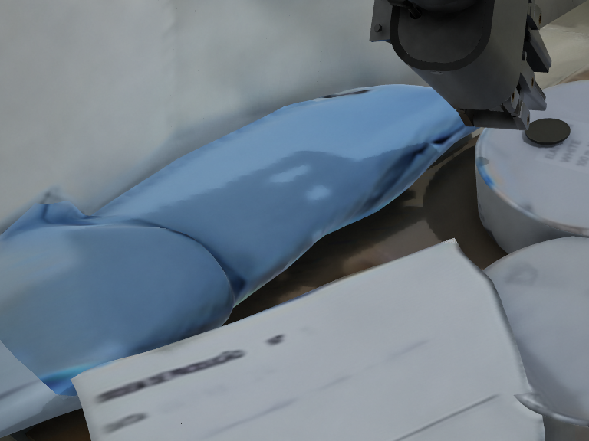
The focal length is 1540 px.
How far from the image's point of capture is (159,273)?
788 millimetres

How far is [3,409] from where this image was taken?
0.768m

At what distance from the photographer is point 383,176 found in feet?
2.864

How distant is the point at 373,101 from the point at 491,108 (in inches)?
8.58

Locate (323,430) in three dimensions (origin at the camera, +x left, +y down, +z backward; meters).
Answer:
(-0.013, 0.098, -0.714)

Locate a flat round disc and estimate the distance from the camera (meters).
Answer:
(541, 134), 0.876 meters

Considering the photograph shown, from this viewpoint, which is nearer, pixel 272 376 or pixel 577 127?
pixel 272 376

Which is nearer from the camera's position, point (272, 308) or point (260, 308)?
point (272, 308)

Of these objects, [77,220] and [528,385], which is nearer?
[528,385]

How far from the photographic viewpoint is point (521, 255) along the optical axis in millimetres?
802

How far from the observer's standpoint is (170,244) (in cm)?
79.7

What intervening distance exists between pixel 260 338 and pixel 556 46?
0.380m

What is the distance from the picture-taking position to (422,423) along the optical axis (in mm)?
707

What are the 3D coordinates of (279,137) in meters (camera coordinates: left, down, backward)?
(0.009, -0.048, -0.893)

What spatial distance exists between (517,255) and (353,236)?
11.8 centimetres

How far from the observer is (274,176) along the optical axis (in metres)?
0.862

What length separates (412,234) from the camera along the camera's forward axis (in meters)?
0.881

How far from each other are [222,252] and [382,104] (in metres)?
0.156
